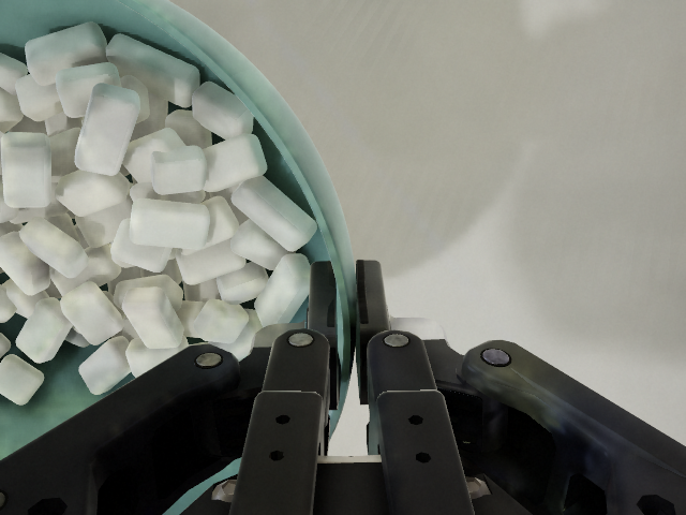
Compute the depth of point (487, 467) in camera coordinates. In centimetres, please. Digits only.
15.5

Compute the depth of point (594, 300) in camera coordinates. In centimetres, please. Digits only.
30.7

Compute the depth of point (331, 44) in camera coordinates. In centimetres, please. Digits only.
28.7

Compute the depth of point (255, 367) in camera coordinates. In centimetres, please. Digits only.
15.9

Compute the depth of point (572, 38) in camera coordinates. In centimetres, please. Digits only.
26.8

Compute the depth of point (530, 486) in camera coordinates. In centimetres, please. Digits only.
15.2

